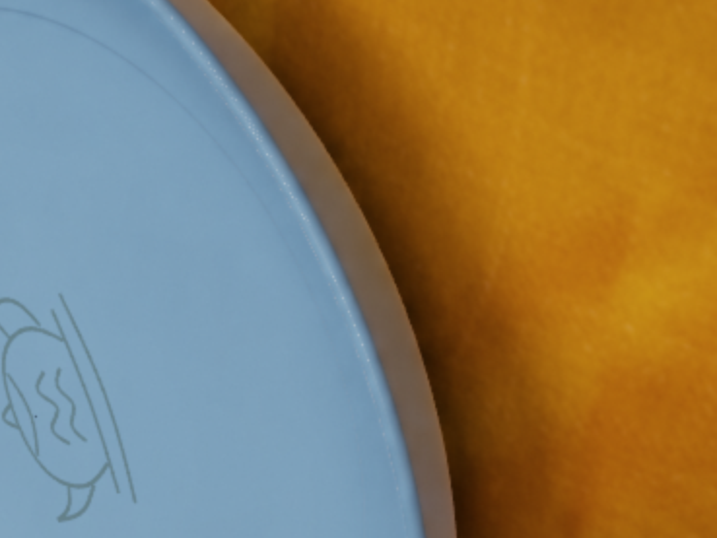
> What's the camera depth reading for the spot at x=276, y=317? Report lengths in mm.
About 250 mm
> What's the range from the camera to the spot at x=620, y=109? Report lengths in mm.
About 209 mm
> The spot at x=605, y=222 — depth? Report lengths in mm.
About 215 mm
